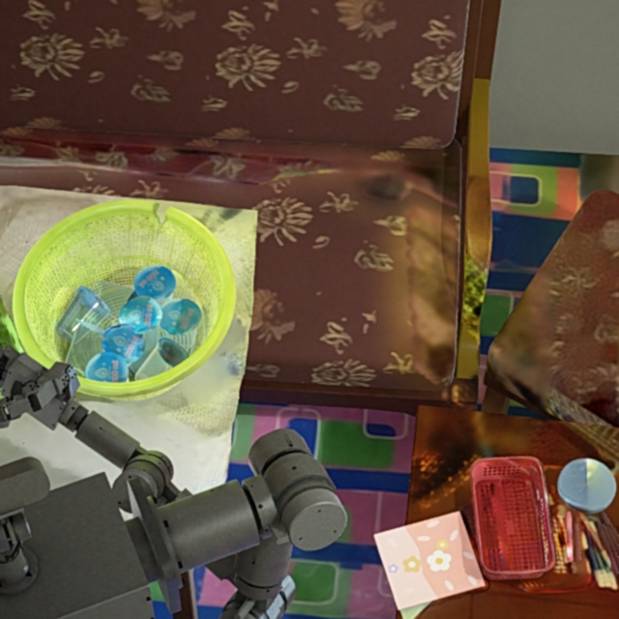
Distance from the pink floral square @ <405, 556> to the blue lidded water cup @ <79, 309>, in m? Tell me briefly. About 0.8 metres.
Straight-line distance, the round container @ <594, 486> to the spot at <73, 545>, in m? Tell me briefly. Estimated: 1.3 metres.
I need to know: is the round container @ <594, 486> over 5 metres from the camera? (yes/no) no
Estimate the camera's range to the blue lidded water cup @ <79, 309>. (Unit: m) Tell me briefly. 3.1 metres from the camera.
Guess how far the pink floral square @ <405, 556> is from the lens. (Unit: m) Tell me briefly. Roughly 3.4 metres.
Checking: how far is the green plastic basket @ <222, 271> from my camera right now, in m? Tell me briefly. Around 3.0 metres.
